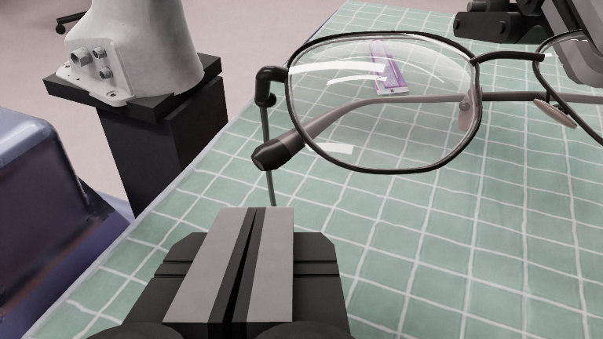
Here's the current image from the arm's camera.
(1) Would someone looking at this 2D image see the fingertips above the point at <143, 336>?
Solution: yes
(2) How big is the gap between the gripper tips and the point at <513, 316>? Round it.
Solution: 14 in
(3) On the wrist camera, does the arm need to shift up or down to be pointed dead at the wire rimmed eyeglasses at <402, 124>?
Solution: up
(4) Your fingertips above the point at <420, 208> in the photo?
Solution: no
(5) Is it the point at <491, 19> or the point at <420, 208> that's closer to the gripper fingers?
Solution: the point at <491, 19>
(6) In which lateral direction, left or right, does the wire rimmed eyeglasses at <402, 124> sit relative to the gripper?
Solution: right
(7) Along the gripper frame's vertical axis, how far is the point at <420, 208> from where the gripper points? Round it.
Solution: down 5 in
